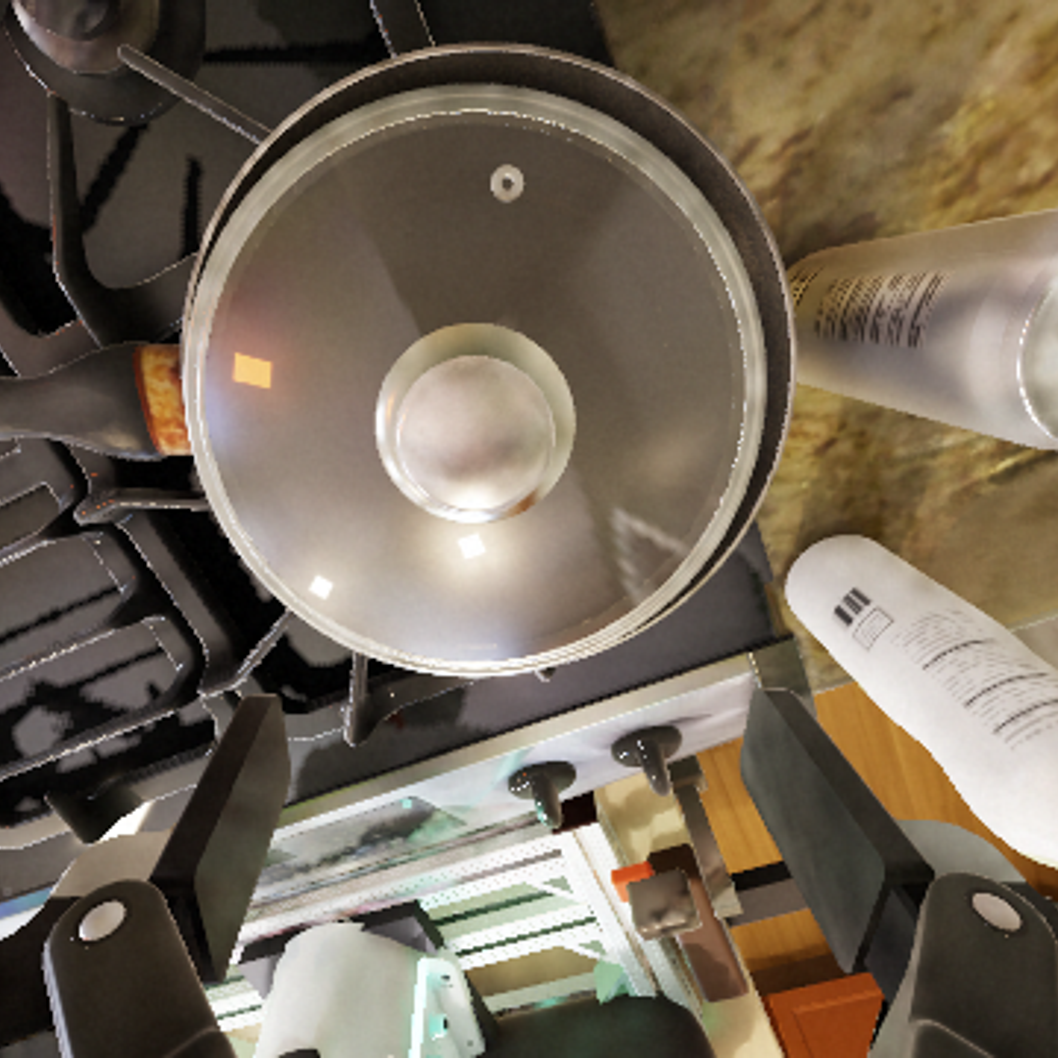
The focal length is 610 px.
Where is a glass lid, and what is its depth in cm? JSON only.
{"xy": [495, 312], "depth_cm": 17.9}
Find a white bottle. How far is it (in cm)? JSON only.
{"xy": [921, 645], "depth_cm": 22.3}
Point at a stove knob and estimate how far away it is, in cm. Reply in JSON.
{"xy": [562, 774], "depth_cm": 38.5}
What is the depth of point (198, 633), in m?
0.320
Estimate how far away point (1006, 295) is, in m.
0.140
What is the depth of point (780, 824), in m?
0.102
